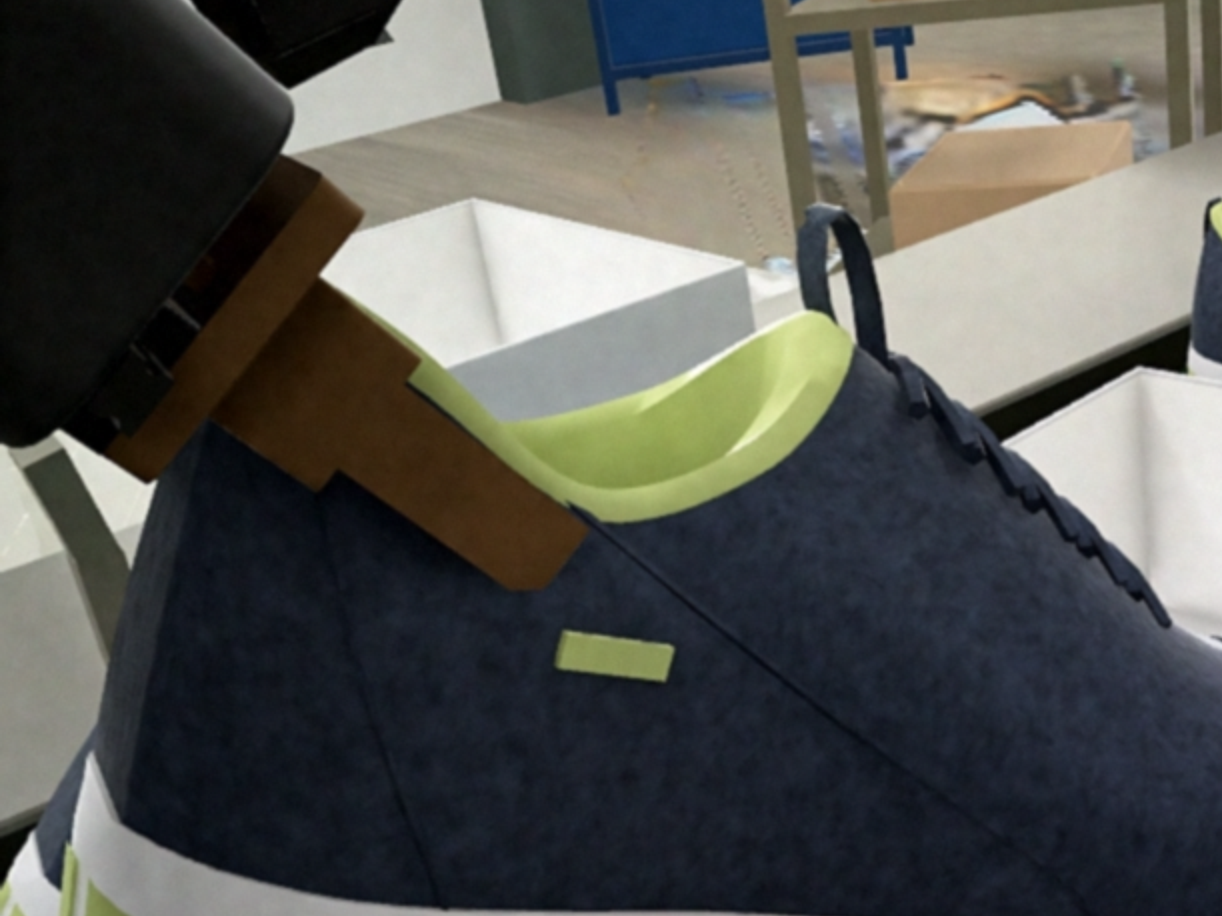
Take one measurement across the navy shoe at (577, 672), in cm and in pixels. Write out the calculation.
True size ≈ 18.2 cm
Opposite edges: (100, 709), (1181, 626)
Apparent size = √((1181 − 100)² + (709 − 626)²) = 1084 px
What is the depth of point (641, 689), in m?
0.244
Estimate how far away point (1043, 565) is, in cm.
29.1
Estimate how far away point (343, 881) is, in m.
0.229
